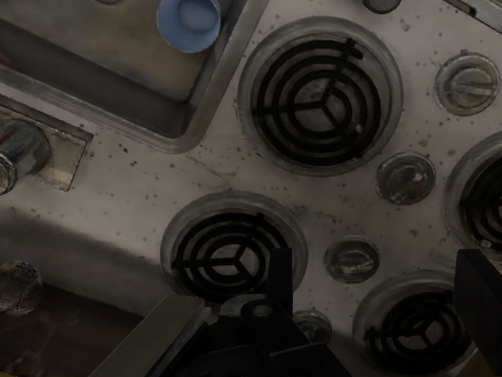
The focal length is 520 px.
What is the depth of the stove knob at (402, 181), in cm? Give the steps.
True span: about 3.6 cm
Opposite edges: (386, 186), (427, 175)
Span in pixels = sqrt((427 - 386)^2 + (186 - 175)^2) = 42 px
Distance = focal length * true span / span in pixels = 520 * 3.6 / 42 = 44.6 cm
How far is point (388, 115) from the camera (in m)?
0.421
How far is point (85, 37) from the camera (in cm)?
45.7
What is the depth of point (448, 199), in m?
0.459
